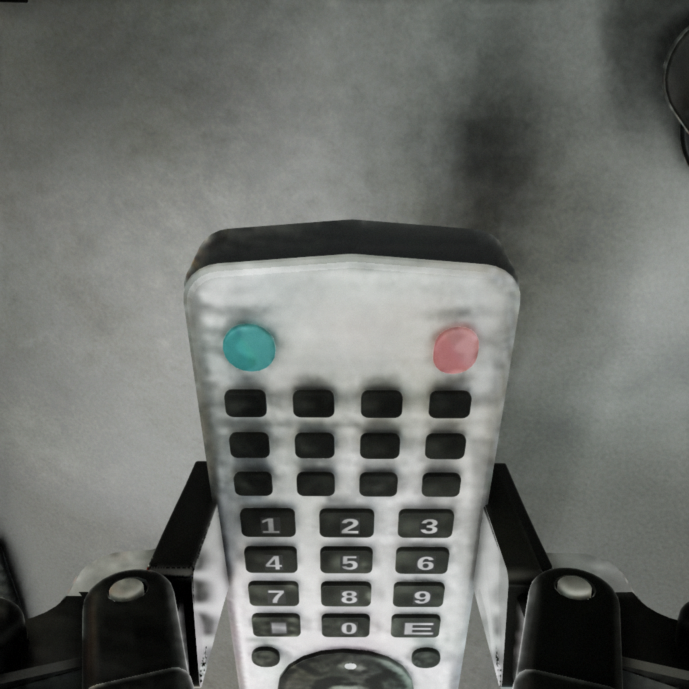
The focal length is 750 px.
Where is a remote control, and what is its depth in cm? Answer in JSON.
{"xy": [329, 373], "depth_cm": 11.2}
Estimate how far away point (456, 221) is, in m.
0.236
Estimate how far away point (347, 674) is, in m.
0.156
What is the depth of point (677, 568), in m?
0.270
